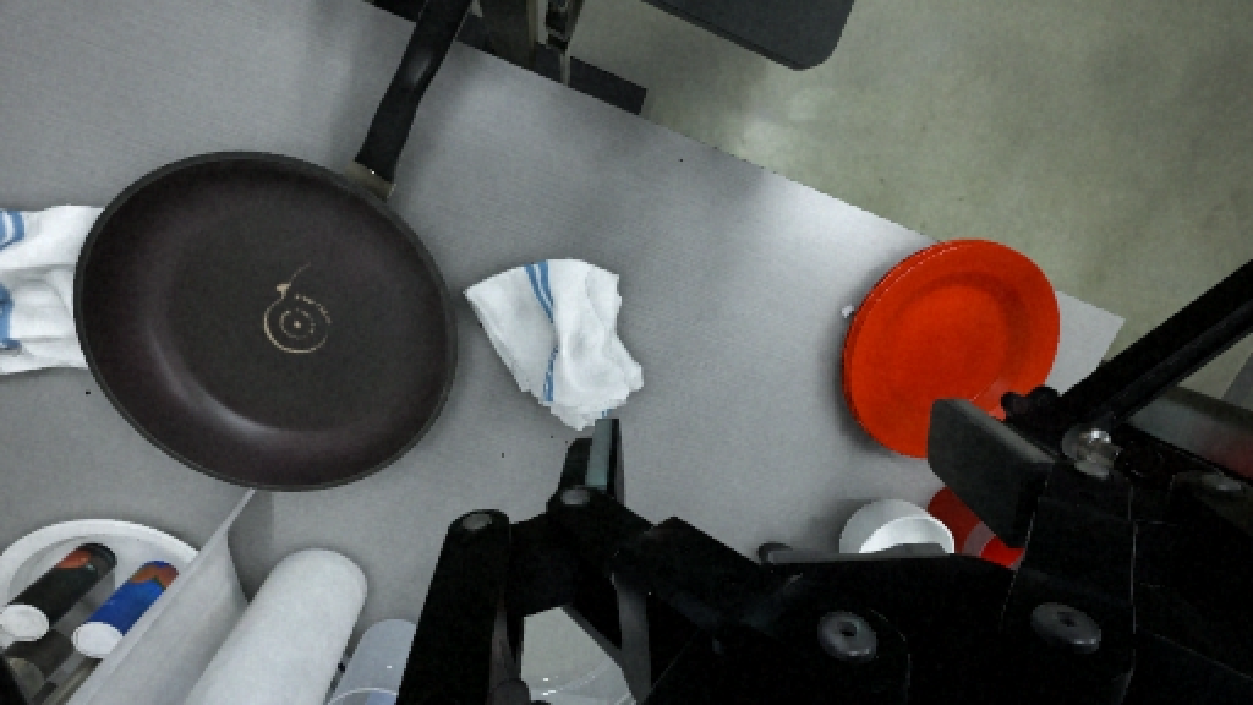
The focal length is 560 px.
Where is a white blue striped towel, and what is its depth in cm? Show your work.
Location: (581, 365)
Endpoints: (529, 264), (611, 408)
Apparent size = sqrt((611 - 529)^2 + (408 - 264)^2) = 166 px
Physical size ≈ 15.7 cm
Depth = focal length * physical size / apparent size = 560 * 15.7 / 166 = 53.0 cm
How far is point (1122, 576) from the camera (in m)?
0.076
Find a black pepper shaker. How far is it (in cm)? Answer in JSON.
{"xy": [45, 598], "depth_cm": 51.3}
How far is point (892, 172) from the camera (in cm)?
155.1
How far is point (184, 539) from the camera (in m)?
0.599
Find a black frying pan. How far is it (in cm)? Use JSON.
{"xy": [192, 309], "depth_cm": 52.8}
